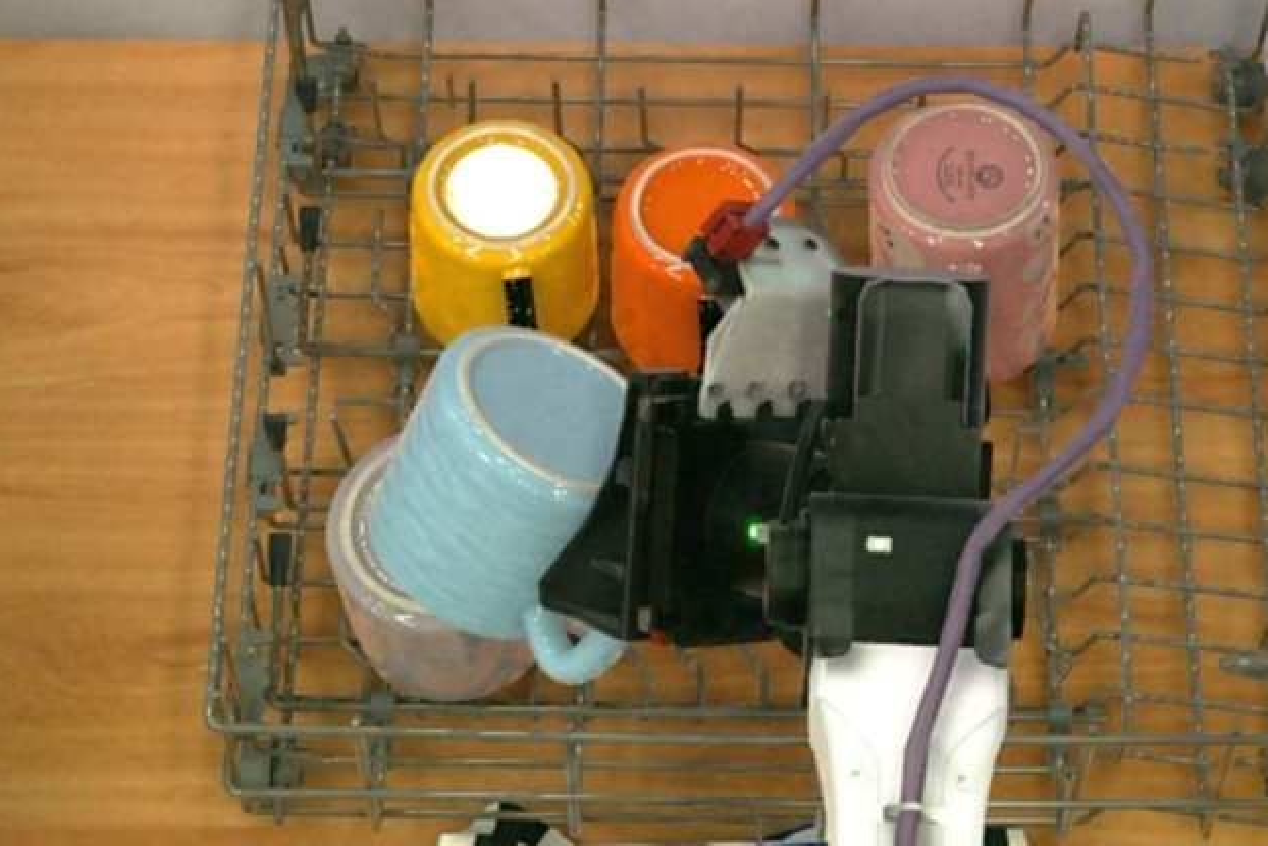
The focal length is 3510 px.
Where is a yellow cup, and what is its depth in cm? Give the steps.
Pixel: (473, 206)
Endpoints: (409, 235), (594, 229)
Size in the image = √((594 − 409)² + (235 − 229)²) = 185 px
Physical size ≈ 8.5 cm
Distance = focal length × physical size ÷ size in the image = 3510 × 8.5 ÷ 185 = 161.3 cm
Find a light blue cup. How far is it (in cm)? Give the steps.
Pixel: (490, 429)
Endpoints: (469, 631), (604, 362)
Size in the image = √((604 − 469)² + (631 − 362)²) = 301 px
Physical size ≈ 12.1 cm
Distance = focal length × physical size ÷ size in the image = 3510 × 12.1 ÷ 301 = 141.1 cm
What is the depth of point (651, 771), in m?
1.610
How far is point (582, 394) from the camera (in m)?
1.403
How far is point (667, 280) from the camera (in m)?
1.596
